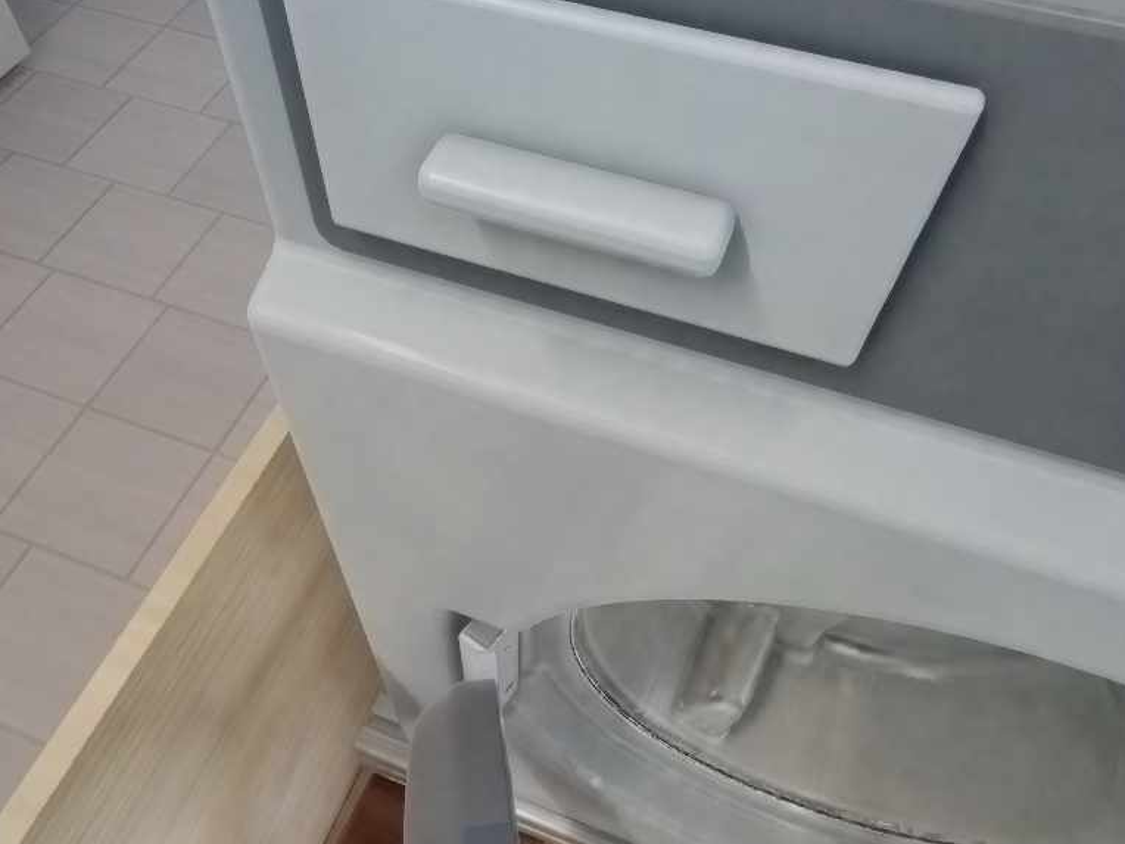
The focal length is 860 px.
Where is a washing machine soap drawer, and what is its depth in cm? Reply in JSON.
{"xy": [776, 249], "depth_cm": 13.3}
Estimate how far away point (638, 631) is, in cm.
39.5
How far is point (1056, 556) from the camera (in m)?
0.15
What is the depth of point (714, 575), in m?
0.20
